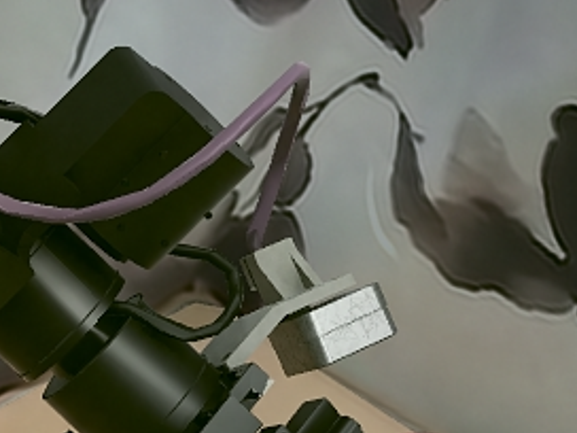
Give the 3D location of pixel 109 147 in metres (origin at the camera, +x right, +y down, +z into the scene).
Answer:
(-0.068, -0.026, 0.693)

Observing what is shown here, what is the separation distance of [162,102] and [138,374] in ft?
0.356

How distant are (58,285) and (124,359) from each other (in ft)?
0.128

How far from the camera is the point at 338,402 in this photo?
1125 millimetres

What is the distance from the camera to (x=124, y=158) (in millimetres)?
698

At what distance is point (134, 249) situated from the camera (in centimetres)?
71.2

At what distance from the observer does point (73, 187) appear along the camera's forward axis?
0.688 m

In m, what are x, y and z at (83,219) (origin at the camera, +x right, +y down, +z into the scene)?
(-0.071, 0.001, 0.634)

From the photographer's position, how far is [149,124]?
69.5cm

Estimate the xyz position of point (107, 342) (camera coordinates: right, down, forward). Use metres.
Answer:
(-0.071, 0.050, 0.722)

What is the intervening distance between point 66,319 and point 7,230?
0.146ft

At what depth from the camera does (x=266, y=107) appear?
24.95 inches

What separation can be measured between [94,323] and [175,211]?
0.179 ft

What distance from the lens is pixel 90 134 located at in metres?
0.692

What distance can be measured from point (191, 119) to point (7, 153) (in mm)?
76

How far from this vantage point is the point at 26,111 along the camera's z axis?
0.733 m

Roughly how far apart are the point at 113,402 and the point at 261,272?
0.344ft

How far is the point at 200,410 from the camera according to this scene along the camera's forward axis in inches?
28.59
